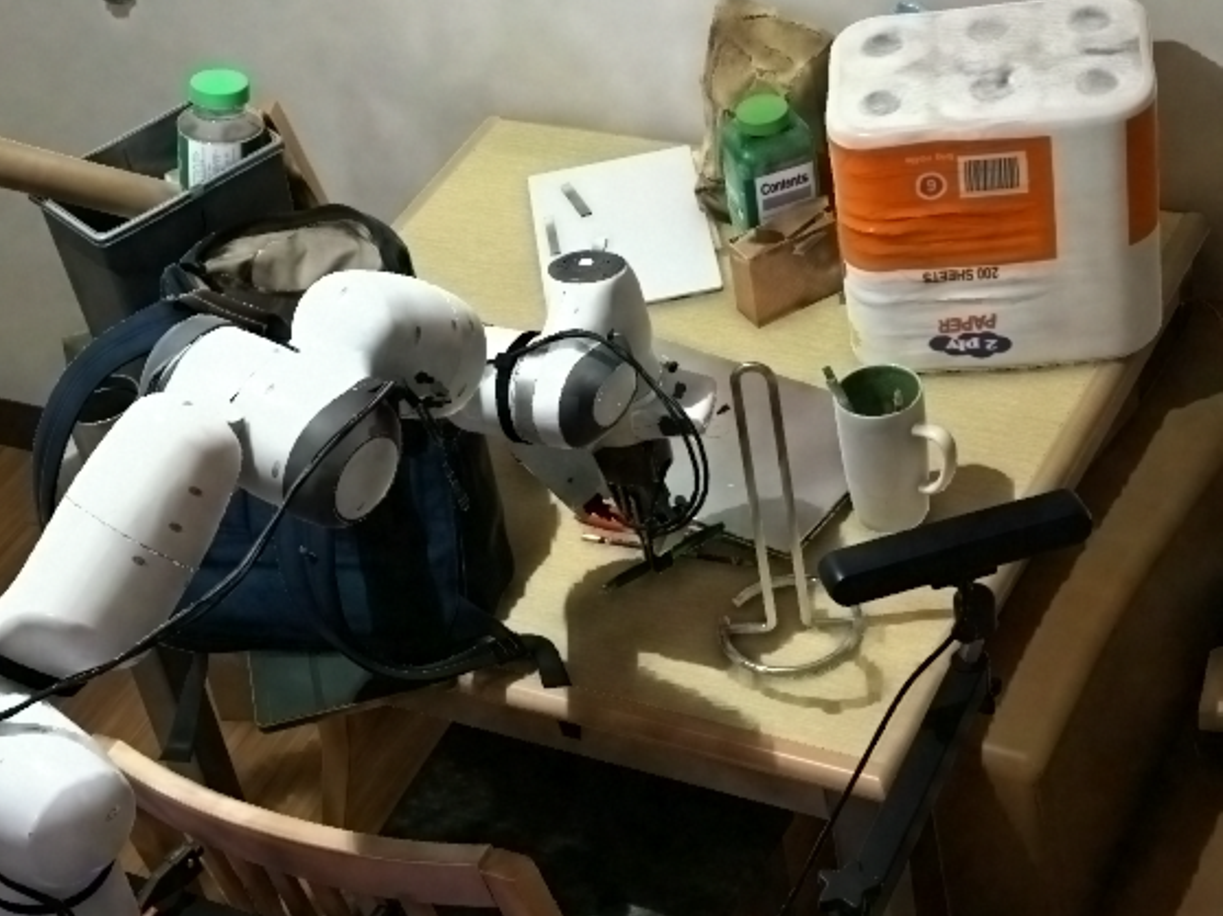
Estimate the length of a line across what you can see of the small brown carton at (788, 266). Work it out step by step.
Real size ~ 10.2 cm
Edge pixels: (768, 221), (806, 306)
Size in pixels = sqrt((806 - 768)**2 + (306 - 221)**2) = 93 px
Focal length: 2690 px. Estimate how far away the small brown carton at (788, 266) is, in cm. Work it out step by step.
Distance = focal length * real size / size in pixels = 2690 * 10.2 / 93 = 295.0 cm
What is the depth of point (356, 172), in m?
3.504
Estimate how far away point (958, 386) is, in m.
2.755
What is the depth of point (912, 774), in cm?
170.0
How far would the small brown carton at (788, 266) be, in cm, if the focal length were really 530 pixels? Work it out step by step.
Distance = focal length * real size / size in pixels = 530 * 10.2 / 93 = 58.1 cm
